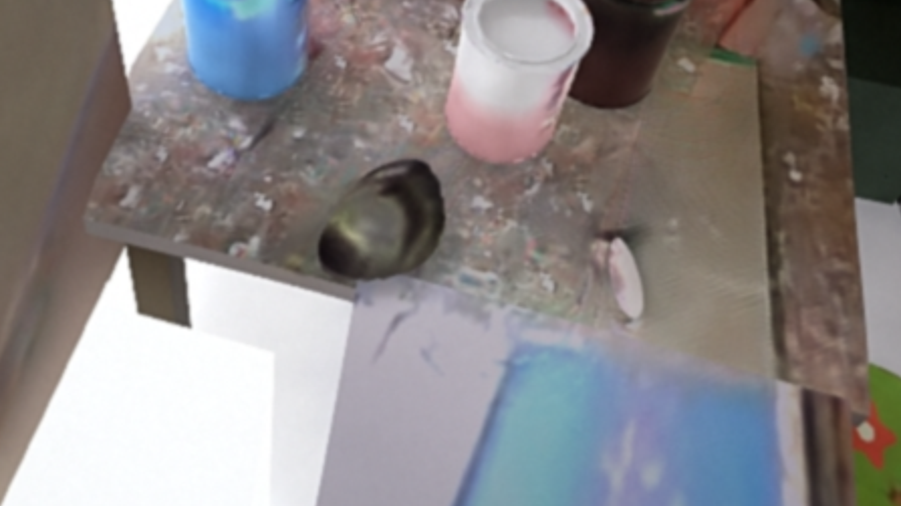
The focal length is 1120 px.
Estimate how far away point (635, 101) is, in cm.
110.3
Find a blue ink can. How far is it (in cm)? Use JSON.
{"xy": [228, 11], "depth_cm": 94.2}
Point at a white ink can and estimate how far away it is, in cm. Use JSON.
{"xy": [527, 19], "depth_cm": 98.8}
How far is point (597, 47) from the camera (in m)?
1.03
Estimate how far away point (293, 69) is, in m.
1.04
